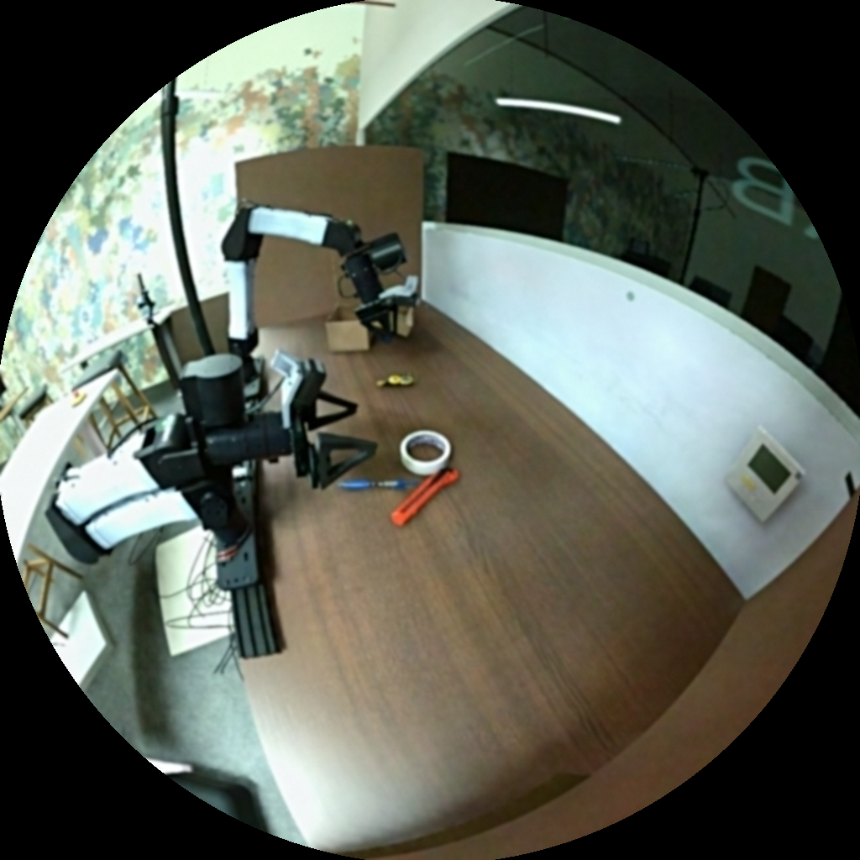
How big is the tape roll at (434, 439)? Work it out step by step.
True span ≈ 8.8 cm
Edges: (401, 453), (449, 453)
Span in the image = 449 − 401 = 48 px
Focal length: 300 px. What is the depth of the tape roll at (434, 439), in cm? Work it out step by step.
Distance from the camera = focal length × true span / span in the image = 300 × 8.8 / 48 = 55.0 cm
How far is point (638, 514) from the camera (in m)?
0.465
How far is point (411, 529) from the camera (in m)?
0.456
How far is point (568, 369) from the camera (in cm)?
68.3
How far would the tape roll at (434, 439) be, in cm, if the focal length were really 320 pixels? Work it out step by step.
Distance from the camera = focal length × true span / span in the image = 320 × 8.8 / 48 = 58.7 cm
